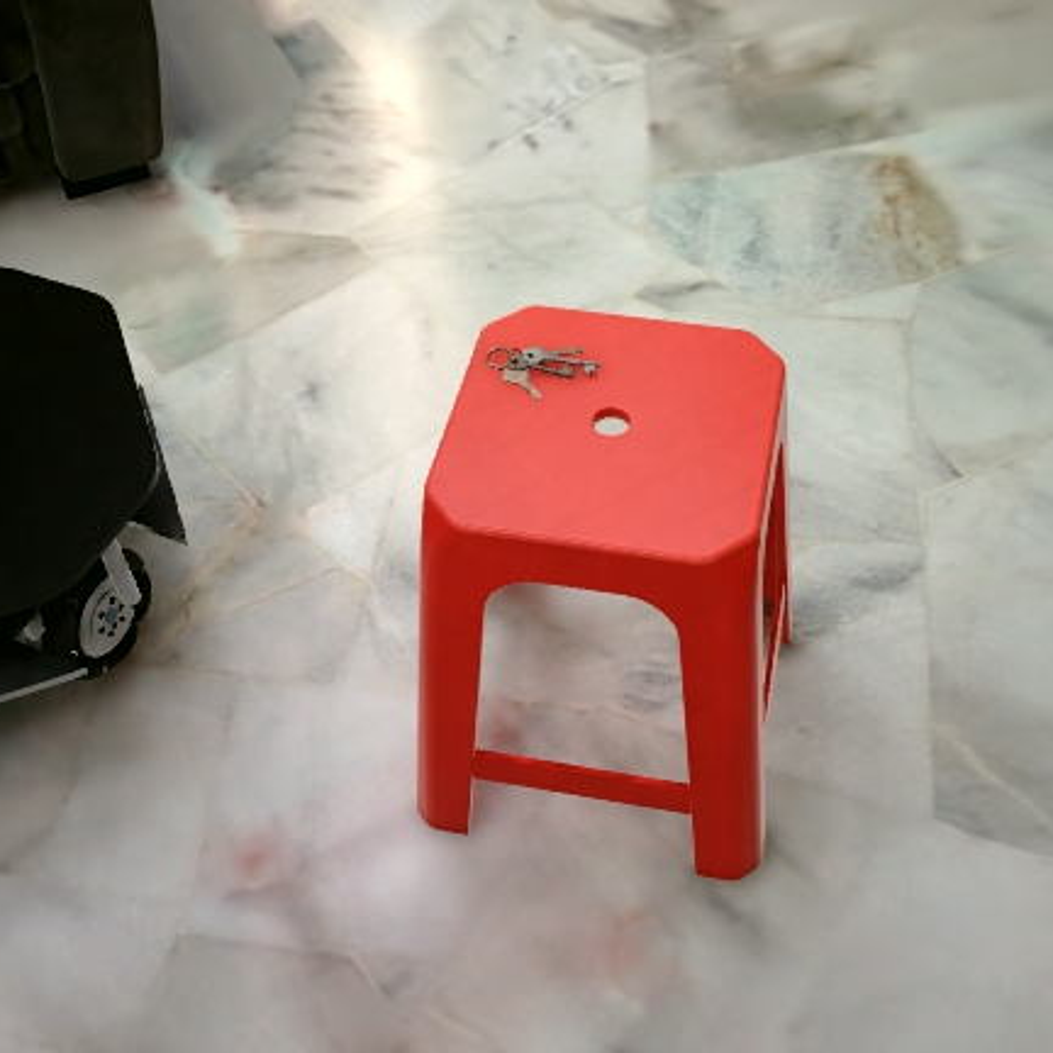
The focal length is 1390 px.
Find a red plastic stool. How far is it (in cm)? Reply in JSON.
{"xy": [698, 483], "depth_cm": 113.6}
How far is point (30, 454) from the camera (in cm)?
141.7
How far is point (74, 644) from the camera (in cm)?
144.8
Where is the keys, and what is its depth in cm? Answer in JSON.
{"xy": [508, 376], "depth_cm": 121.8}
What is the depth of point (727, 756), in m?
1.25
